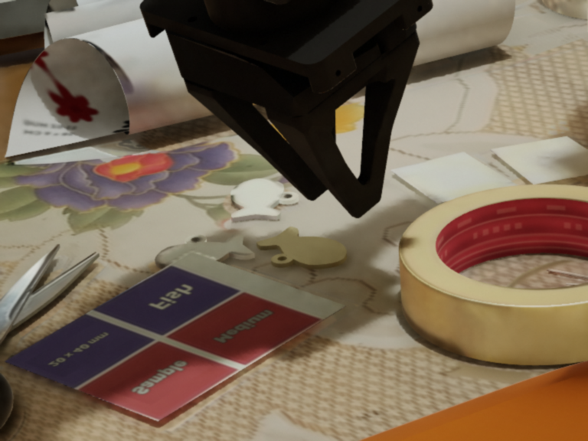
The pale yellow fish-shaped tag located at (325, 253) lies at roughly nine hundred forty-one millimetres from the camera.
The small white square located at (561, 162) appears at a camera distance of one thousand nine millimetres.
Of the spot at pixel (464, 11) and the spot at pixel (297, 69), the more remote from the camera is the spot at pixel (464, 11).
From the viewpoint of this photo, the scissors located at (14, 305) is nine hundred nine millimetres away.
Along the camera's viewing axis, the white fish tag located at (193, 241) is nine hundred sixty-one millimetres out.
